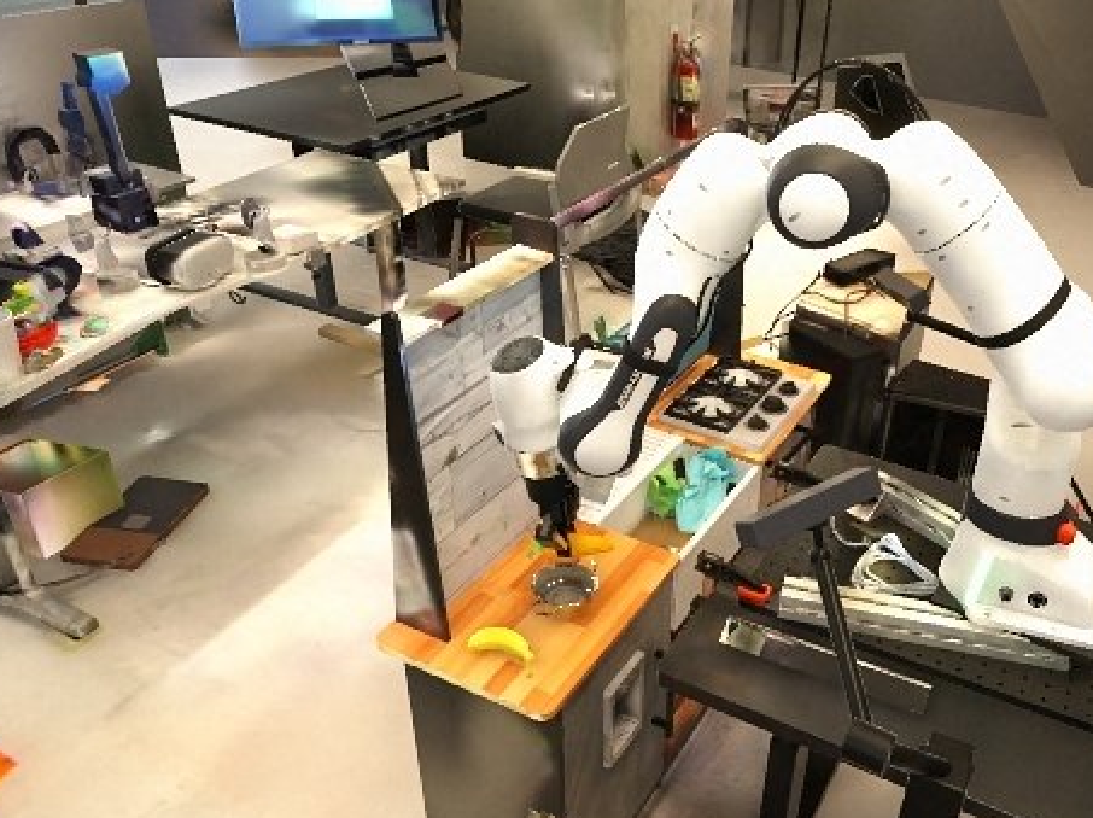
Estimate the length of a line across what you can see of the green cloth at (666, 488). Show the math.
True span ≈ 12.0 cm
Edges: (656, 511), (682, 453)
Span in pixels = √((682 - 656)² + (511 - 453)²) = 64 px
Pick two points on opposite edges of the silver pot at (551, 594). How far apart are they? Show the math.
True span ≈ 10.1 cm
Edges: (531, 587), (598, 587)
Span in pixels = 598 - 531 = 67 px
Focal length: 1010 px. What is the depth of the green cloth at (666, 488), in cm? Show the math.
Depth = focal length × true span / span in pixels = 1010 × 12.0 / 64 = 189.4 cm
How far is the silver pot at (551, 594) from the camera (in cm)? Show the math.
Depth = focal length × true span / span in pixels = 1010 × 10.1 / 67 = 152.3 cm
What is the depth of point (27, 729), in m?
1.974
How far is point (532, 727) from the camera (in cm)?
143.3
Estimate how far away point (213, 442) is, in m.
2.848
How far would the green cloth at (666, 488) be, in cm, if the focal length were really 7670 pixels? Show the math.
Depth = focal length × true span / span in pixels = 7670 × 12.0 / 64 = 1438.1 cm
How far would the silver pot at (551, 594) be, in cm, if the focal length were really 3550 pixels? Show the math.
Depth = focal length × true span / span in pixels = 3550 × 10.1 / 67 = 535.1 cm
